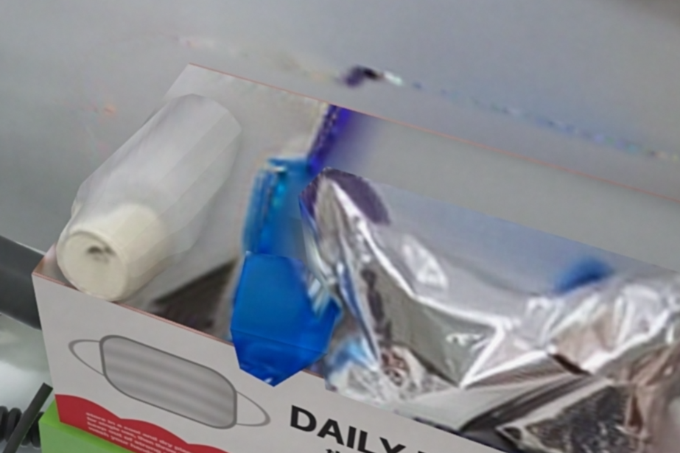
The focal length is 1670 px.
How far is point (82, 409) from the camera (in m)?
0.575
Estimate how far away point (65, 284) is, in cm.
50.4
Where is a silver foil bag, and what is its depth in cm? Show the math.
Position in the image: (595, 348)
Edge pixels: (470, 440), (534, 228)
Size in the image = sqrt((534 - 470)^2 + (440 - 228)^2) = 221 px
Actual size: about 6.3 cm
Depth = focal length * actual size / size in the image = 1670 * 6.3 / 221 = 47.6 cm
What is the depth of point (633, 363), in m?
0.457
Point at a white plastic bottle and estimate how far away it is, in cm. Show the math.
Position in the image: (164, 180)
Edge pixels: (124, 143), (212, 211)
Size in the image = sqrt((212 - 124)^2 + (211 - 143)^2) = 111 px
Actual size: about 3.4 cm
Depth = focal length * actual size / size in the image = 1670 * 3.4 / 111 = 51.2 cm
